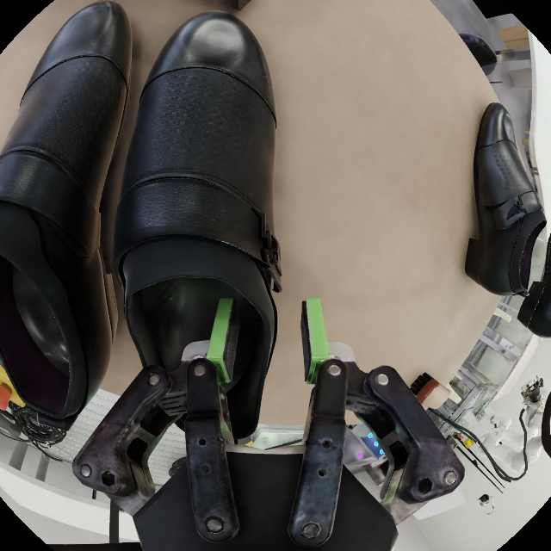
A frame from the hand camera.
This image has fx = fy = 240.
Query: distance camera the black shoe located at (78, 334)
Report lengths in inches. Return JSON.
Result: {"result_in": 3.5}
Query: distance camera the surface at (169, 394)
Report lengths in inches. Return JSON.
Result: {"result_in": 3.1}
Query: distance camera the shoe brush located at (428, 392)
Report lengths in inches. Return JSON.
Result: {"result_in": 12.3}
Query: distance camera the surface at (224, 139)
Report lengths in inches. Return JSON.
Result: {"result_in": 3.7}
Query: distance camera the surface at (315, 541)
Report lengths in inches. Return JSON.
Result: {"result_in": 1.4}
